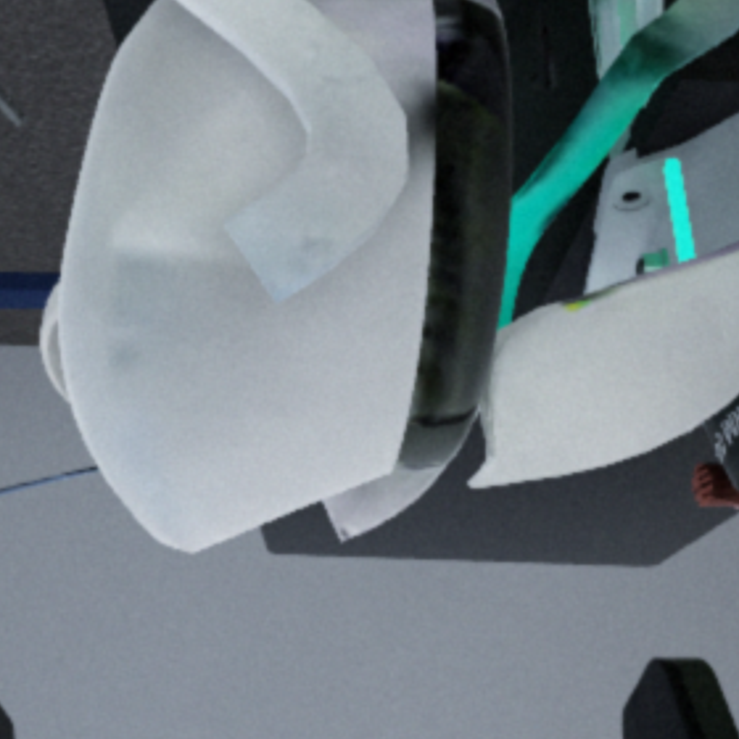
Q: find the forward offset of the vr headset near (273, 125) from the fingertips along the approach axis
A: 9.1 cm.
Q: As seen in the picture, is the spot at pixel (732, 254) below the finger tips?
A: No.
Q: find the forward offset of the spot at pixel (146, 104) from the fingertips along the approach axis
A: 9.8 cm.
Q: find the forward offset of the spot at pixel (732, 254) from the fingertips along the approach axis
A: 10.7 cm.
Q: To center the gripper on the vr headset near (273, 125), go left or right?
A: Left.
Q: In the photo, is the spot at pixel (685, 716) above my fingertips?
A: No.
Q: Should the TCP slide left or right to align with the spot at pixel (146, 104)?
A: Left.
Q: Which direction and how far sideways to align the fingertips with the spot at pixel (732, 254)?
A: 10.6 cm to the right.
